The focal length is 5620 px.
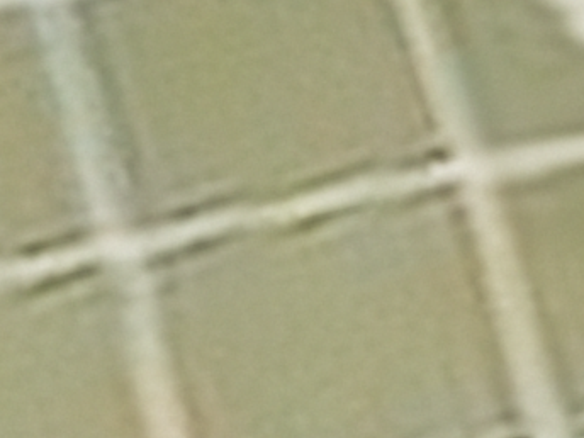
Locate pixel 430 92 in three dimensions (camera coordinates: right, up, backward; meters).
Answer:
(0.019, 0.018, -0.784)

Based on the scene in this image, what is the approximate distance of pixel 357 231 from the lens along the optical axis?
0.771 metres

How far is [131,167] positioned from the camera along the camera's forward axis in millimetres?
779

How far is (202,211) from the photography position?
774 millimetres

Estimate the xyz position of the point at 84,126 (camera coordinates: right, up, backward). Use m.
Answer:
(-0.029, 0.013, -0.783)

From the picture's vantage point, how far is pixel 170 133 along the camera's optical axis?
2.565 feet

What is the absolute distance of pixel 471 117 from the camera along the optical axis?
78.1cm

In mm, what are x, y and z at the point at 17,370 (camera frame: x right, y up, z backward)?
(-37, -21, -760)

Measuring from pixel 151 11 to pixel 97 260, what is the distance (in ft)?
0.143

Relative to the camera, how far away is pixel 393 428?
2.466 feet

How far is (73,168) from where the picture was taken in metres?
0.779

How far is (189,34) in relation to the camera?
0.792 m

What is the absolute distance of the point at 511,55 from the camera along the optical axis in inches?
30.99
